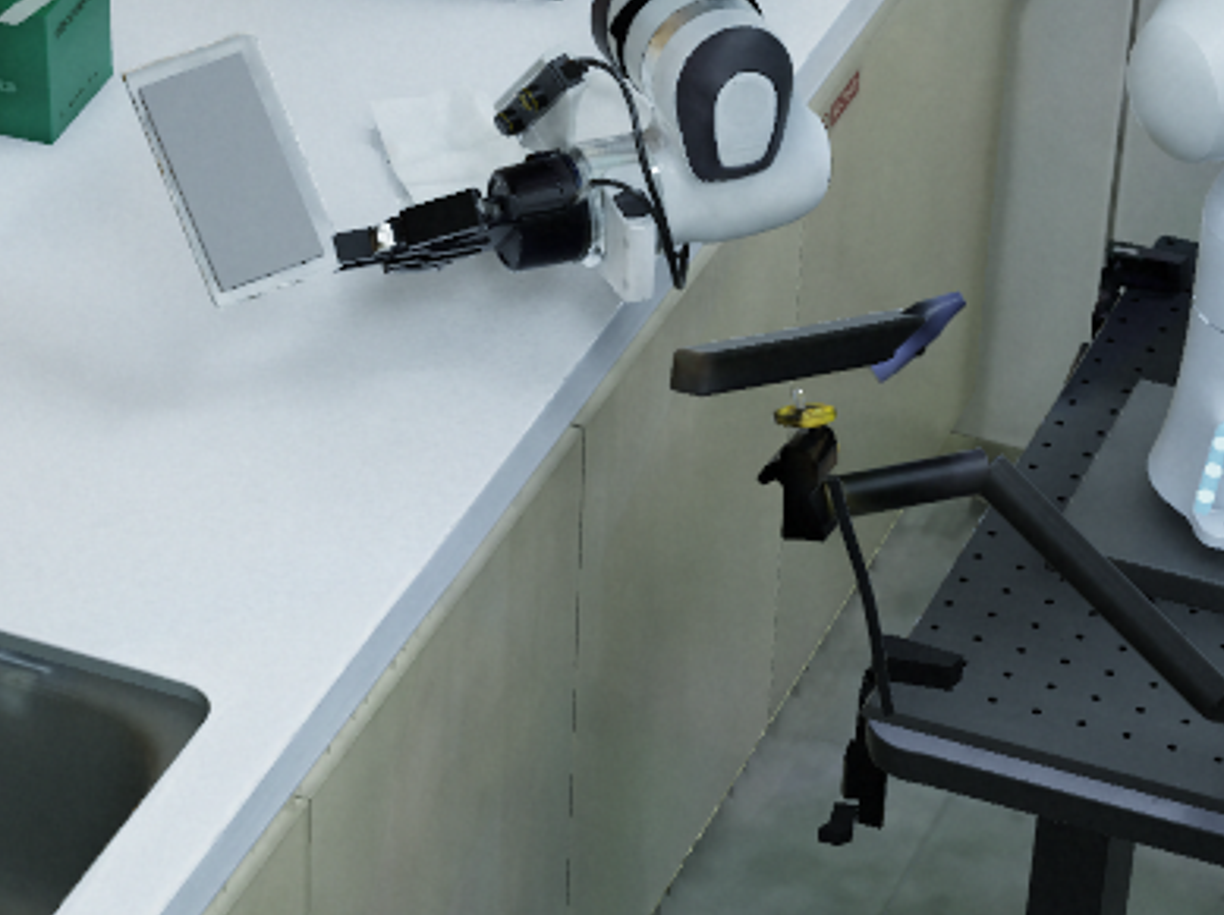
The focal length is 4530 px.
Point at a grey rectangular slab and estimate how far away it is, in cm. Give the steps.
Location: (209, 105)
Edges: (187, 50), (283, 289)
Apparent size = √((283 - 187)² + (289 - 50)²) = 258 px
Actual size ≈ 17.7 cm
Distance = focal length · actual size / apparent size = 4530 · 17.7 / 258 = 310.8 cm
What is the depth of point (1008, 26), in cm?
413.7
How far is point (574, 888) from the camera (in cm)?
352.8
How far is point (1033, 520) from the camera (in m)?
2.800
